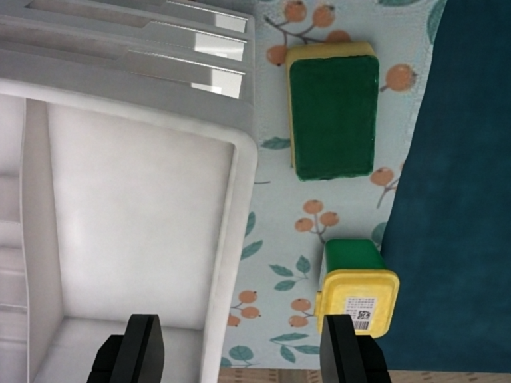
the white divided tray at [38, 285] lateral offset from jaws:
left by 10 cm
pixel [13, 323] lateral offset from jaws:
left by 13 cm
pixel [225, 283] lateral offset from jaws:
left by 1 cm
pixel [118, 301] lateral offset from jaws:
left by 7 cm
TCP to the white divided tray along tool axis:
7 cm
